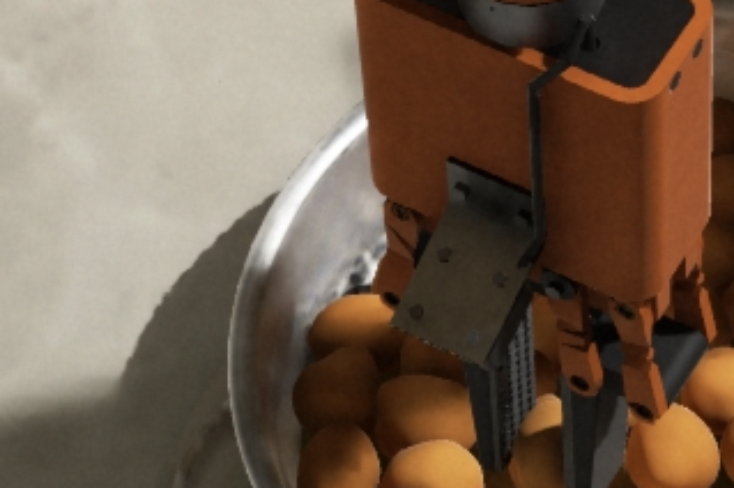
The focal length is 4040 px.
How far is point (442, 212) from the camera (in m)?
1.024
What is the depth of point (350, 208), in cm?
123.2
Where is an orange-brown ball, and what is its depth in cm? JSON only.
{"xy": [332, 447], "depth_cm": 118.2}
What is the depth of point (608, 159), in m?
0.968
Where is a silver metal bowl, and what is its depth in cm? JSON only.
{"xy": [343, 206], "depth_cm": 122.7}
